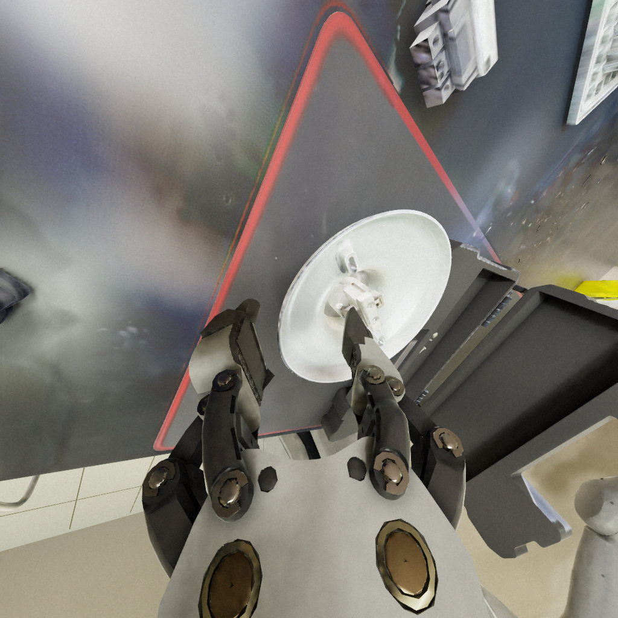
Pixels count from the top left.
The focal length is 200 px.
distance camera to the small electrical module at (x=463, y=45) - 10 cm
direct distance point (x=306, y=105)–the small electrical module at (x=463, y=45) - 8 cm
farther from lens, point (x=372, y=140) or point (x=579, y=347) - point (x=579, y=347)
farther of point (x=422, y=166) and point (x=306, y=105) - point (x=422, y=166)
point (x=305, y=279) depth - 11 cm
distance camera to point (x=294, y=155) - 11 cm
camera range to point (x=352, y=494) - 5 cm
true distance point (x=372, y=140) to point (x=305, y=279) - 10 cm
